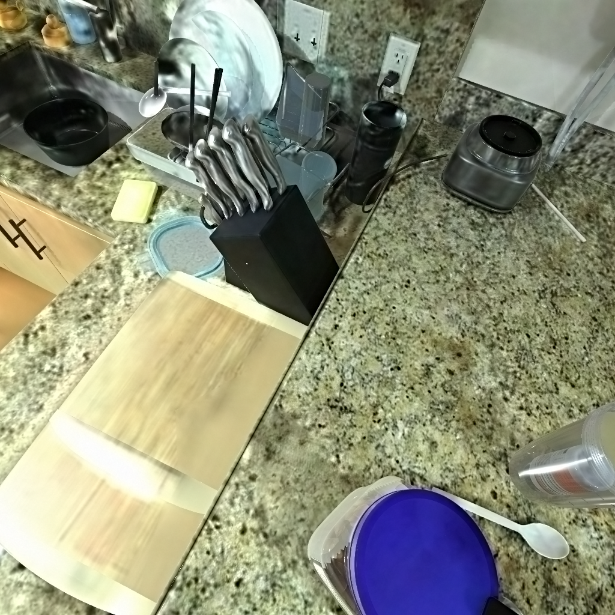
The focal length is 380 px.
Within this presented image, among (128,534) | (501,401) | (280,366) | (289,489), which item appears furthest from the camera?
(280,366)

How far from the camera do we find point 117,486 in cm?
54.9

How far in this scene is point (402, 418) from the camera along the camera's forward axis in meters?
0.548

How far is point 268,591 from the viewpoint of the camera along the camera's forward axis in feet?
1.413

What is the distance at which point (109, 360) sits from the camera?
64.1 cm

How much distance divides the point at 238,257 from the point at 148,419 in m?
0.296

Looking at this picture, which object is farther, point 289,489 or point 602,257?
point 602,257

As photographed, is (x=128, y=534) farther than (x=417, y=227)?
No

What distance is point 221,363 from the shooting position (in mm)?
659

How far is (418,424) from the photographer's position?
54.7 centimetres

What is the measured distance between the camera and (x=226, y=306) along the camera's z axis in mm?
717

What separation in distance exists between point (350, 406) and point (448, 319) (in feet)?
0.774

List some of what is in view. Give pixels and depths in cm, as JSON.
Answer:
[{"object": "knife block", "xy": [278, 245], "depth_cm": 59.3}, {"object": "white plastic spoon", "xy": [539, 541], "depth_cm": 48.4}, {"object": "kitchen knife", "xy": [204, 174], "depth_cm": 58.3}]

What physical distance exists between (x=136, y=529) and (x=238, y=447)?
170 millimetres

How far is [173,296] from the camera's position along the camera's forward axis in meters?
0.716

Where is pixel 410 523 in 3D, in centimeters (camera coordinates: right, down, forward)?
(8.3, 17.5, 30.7)

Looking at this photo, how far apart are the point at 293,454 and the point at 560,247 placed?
2.179ft

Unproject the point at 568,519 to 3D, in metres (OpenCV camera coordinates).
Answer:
(0.347, 0.282, 0.503)
